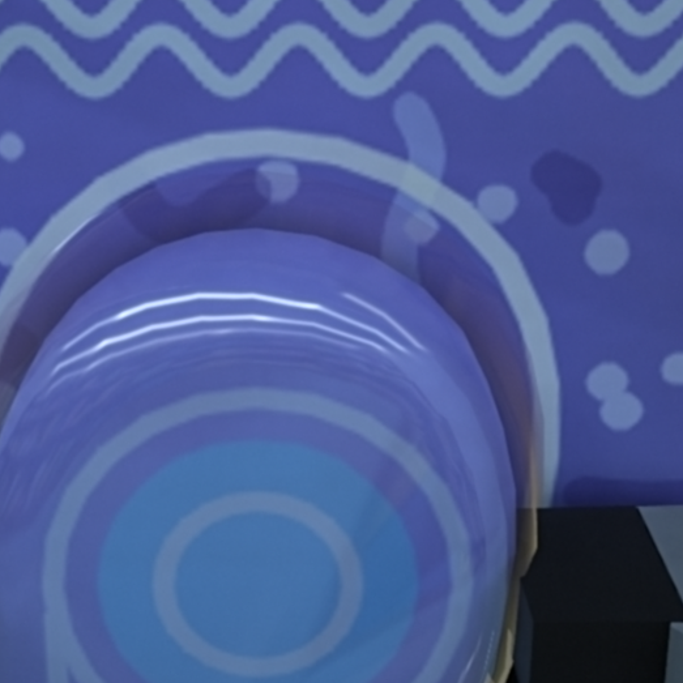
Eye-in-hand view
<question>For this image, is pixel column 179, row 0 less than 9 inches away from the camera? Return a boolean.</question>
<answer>true</answer>
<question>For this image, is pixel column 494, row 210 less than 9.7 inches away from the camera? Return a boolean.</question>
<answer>true</answer>
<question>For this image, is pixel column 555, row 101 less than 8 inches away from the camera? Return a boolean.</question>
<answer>true</answer>
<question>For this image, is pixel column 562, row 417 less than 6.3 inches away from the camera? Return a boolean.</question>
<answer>true</answer>
